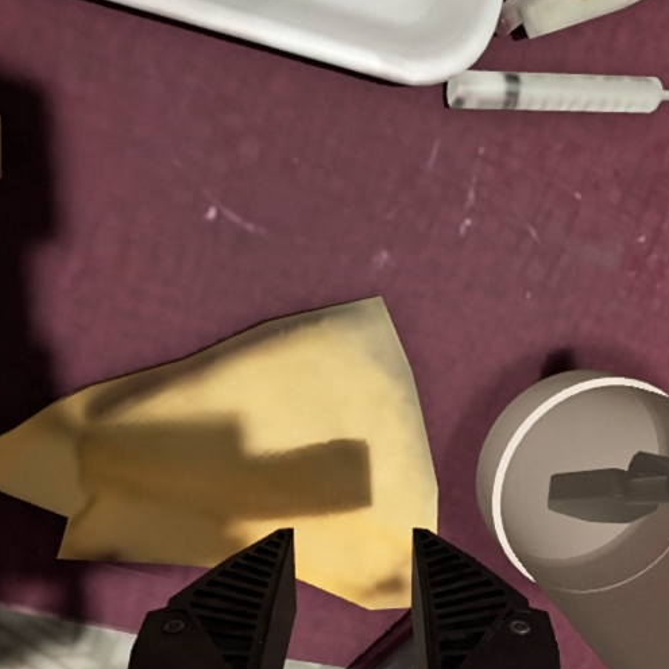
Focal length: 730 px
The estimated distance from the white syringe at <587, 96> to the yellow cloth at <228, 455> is 20 cm.
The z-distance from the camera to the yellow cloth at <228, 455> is 28 cm.
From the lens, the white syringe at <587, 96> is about 29 cm away.
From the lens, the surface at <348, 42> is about 26 cm away.
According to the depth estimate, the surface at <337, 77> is 28 cm from the camera.
